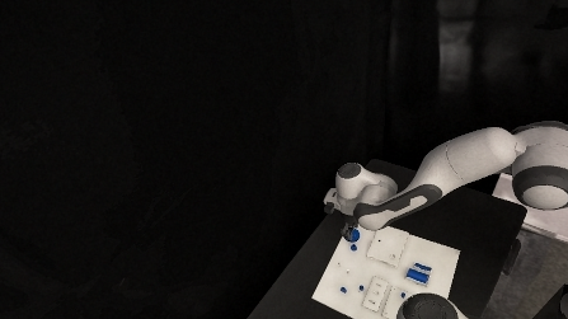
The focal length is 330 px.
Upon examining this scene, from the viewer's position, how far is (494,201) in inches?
52.55

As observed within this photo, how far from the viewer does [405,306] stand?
0.513 meters

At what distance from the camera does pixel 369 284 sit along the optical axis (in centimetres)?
116.5

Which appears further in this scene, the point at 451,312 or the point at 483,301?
the point at 483,301

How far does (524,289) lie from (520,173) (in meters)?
1.477

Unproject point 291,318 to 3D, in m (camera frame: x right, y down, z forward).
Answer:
(0.023, 0.554, 1.121)

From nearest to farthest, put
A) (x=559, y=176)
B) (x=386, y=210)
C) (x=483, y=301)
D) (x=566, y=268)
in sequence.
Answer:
(x=559, y=176) → (x=386, y=210) → (x=483, y=301) → (x=566, y=268)

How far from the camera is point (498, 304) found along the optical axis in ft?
5.846

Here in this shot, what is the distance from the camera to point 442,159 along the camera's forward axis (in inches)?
32.53

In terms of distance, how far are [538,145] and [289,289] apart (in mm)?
848

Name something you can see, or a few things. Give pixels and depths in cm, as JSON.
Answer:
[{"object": "white task board", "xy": [389, 263], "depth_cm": 119.6}]

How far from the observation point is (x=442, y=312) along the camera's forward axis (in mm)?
488

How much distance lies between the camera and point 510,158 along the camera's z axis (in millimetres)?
753

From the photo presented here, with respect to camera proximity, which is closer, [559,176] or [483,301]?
[559,176]

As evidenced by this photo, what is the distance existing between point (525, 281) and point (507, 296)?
0.137 meters

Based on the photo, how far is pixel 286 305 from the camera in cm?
115.5

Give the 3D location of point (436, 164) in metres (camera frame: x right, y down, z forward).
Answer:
(0.362, 0.016, 0.836)

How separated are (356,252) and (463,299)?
13.83 inches
